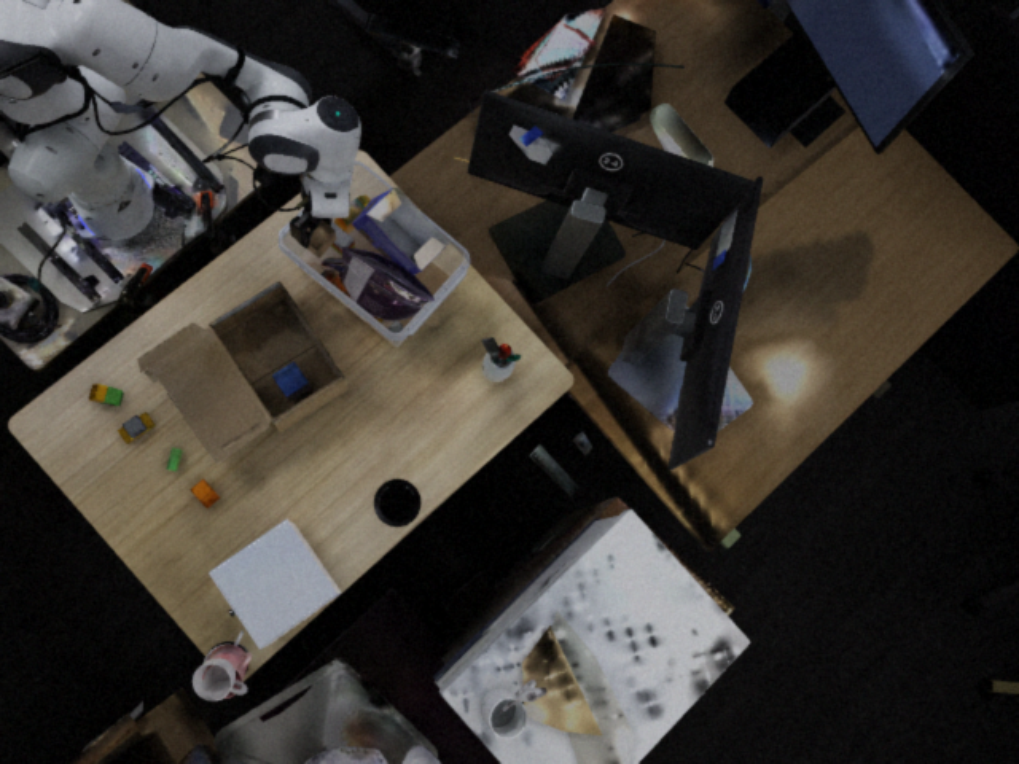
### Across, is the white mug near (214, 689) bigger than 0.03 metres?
Yes

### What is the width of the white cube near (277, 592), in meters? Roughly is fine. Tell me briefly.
The white cube near (277, 592): about 0.2 metres.

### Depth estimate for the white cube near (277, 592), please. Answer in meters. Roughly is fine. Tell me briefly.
The white cube near (277, 592) sits about 1.7 metres away.

